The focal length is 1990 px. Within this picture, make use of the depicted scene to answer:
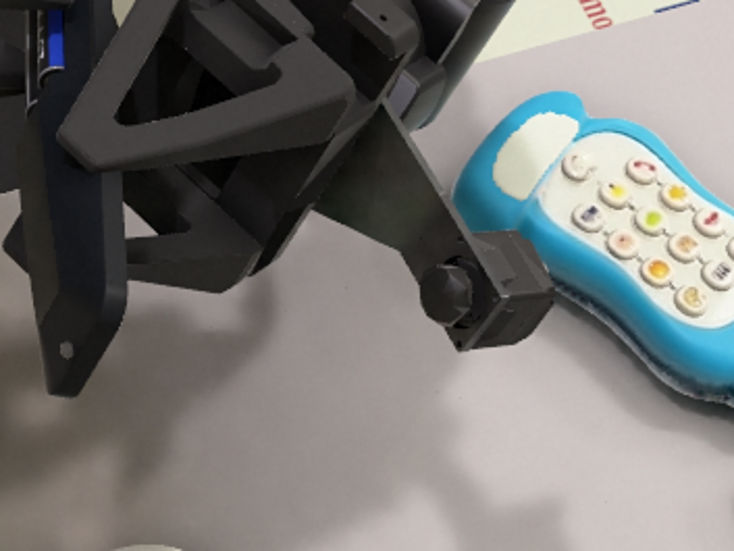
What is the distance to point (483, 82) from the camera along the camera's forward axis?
79.2 cm

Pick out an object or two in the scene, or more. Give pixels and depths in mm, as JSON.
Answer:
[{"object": "blue toy phone", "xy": [577, 192], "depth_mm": 728}]

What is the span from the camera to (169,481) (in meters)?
0.686

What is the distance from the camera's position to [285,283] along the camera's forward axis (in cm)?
73.3

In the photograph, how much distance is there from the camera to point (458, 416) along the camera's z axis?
710mm

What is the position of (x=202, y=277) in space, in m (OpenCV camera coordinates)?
(-0.047, 0.001, 0.570)

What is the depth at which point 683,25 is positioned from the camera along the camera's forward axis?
32.12 inches

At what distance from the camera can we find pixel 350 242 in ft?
2.446

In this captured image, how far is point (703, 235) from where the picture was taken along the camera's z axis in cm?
72.4

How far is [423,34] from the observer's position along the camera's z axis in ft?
1.996

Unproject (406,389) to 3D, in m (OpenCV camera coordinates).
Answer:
(0.014, 0.041, 0.714)
